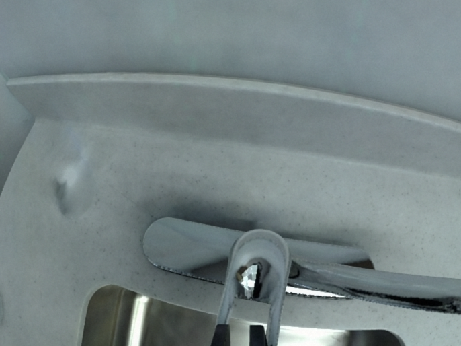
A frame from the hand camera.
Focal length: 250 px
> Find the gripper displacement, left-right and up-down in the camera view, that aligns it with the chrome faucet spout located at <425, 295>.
Move 4.8 in right and 0.2 in up.
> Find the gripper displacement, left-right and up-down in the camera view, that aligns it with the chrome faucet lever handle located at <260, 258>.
Move 0.4 in right and 1.4 in up.
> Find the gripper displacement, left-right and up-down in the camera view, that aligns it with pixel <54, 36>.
Move 8.5 in left and 9.5 in up.
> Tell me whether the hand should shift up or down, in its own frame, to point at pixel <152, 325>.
You'd move down.
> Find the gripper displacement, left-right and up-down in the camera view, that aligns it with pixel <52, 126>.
Move 13.5 in left and 7.2 in up.
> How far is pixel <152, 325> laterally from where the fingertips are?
My estimate is 6.3 in left.
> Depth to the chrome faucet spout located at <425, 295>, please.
Its depth is about 5.0 in.
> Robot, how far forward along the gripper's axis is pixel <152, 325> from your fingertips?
Approximately 9.8 in.
